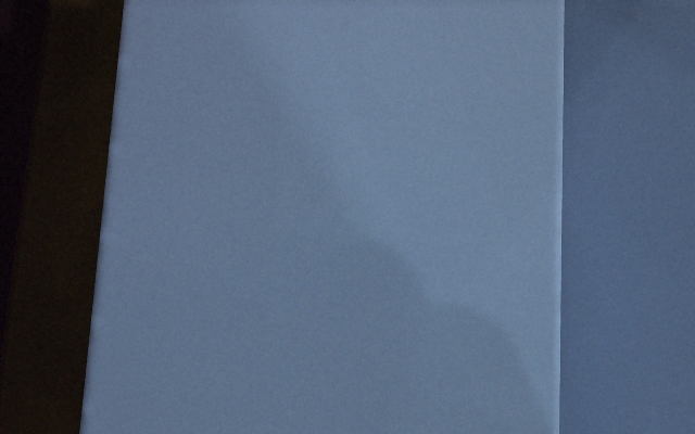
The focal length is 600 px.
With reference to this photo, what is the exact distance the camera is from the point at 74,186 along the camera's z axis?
19.9 centimetres

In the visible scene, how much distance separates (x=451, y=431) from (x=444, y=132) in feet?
0.115

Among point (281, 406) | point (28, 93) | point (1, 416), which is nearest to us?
point (281, 406)

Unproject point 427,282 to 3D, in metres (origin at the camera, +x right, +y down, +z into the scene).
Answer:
(0.009, 0.008, 0.071)

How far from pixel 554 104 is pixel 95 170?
167mm

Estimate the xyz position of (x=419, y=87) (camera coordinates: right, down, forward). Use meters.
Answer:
(0.009, -0.016, 0.074)

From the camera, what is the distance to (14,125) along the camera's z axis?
278 mm

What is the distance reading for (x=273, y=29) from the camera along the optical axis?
0.074 meters

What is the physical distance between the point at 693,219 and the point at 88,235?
17.4 cm

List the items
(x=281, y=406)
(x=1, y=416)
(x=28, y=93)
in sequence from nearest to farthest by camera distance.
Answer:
(x=281, y=406), (x=1, y=416), (x=28, y=93)

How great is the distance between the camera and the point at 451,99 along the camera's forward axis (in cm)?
7.3

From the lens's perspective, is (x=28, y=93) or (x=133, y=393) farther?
(x=28, y=93)

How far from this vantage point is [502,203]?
7.2 cm

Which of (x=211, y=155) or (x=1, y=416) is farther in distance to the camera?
(x=1, y=416)

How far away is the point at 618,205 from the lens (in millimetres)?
130

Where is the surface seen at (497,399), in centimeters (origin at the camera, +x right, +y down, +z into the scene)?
(1.7, 2.1, 7.0)

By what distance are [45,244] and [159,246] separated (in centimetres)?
14.8

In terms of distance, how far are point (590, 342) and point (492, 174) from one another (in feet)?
0.234

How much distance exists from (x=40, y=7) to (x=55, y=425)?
8.18 inches

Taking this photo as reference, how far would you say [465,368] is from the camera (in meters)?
0.070

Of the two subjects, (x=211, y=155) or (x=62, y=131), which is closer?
(x=211, y=155)

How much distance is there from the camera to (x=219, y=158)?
73 mm

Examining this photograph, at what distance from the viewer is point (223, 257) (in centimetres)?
7.1
